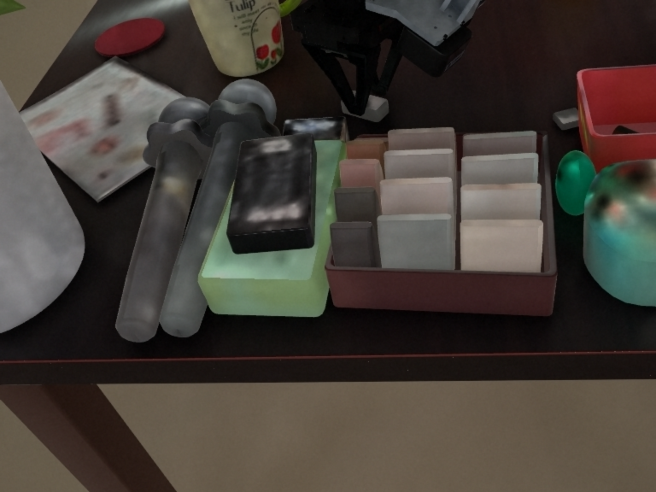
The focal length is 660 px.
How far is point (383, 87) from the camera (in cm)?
59.9
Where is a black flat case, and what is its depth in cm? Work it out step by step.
Position in the image: (289, 195)
Opposite edges: (232, 192), (315, 195)
Apparent size = sqrt((315 - 232)^2 + (195 - 192)^2) = 83 px
Actual size ≈ 6.0 cm
Depth = focal length * actual size / apparent size = 660 * 6.0 / 83 = 47.7 cm
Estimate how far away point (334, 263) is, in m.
0.446
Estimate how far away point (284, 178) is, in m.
0.477
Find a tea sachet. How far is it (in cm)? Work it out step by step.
Position in the image: (519, 237)
Opposite edges: (460, 245), (542, 245)
Apparent size = 542 - 460 = 82 px
Actual size ≈ 4.8 cm
Depth = focal length * actual size / apparent size = 660 * 4.8 / 82 = 38.6 cm
